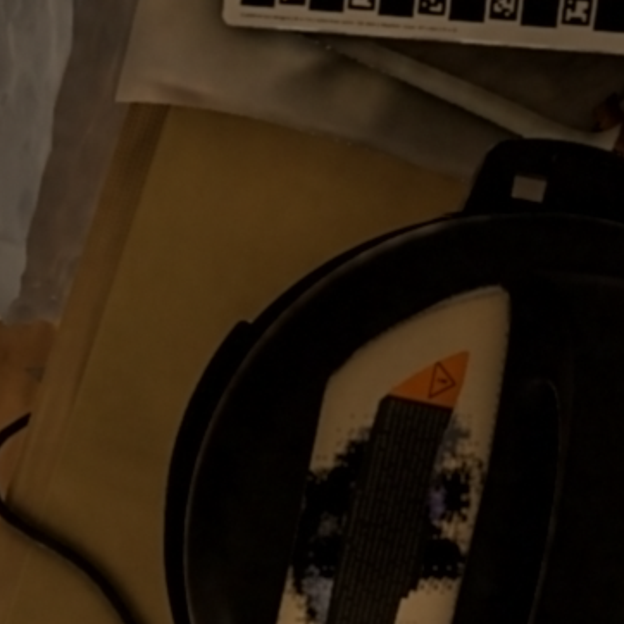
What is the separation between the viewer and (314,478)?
0.989 feet

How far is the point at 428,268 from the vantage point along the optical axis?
30.2cm

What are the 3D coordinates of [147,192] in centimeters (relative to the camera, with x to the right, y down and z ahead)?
(-10.1, -7.3, 56.7)

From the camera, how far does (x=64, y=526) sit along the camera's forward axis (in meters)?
0.577

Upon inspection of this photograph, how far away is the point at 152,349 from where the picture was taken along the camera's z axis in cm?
57.1

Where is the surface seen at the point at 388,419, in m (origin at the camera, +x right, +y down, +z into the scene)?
(0.026, 0.036, 0.299)

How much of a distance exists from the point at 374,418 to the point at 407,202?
286 mm

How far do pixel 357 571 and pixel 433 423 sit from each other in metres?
0.057

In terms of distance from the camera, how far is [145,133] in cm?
56.6

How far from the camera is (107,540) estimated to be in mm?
577

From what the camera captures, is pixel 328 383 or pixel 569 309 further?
pixel 328 383

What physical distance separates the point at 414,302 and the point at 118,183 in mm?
320

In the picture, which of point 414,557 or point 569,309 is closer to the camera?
point 569,309

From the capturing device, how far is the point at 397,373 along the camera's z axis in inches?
11.80

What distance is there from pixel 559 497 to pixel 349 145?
350 mm

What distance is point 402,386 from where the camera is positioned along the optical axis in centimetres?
29.9

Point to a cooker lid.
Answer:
(578,466)
